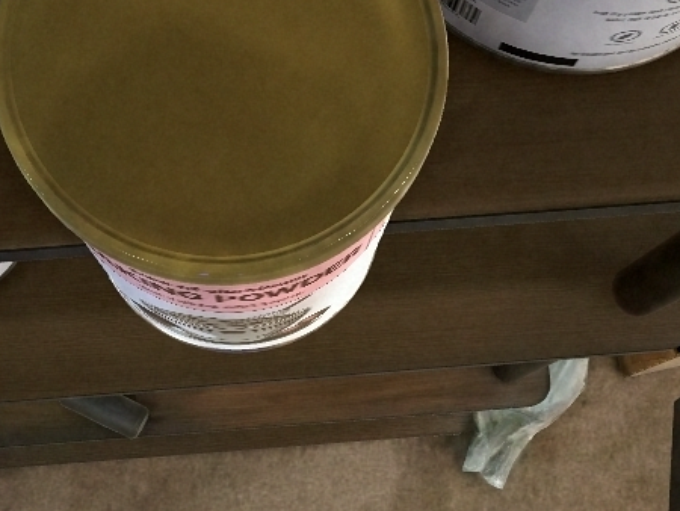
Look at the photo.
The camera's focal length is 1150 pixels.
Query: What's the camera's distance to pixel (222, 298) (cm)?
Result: 19.4cm.
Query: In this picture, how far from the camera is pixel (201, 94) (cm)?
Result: 17.3cm.
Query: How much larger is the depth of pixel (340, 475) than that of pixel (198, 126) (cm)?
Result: 114.6cm.
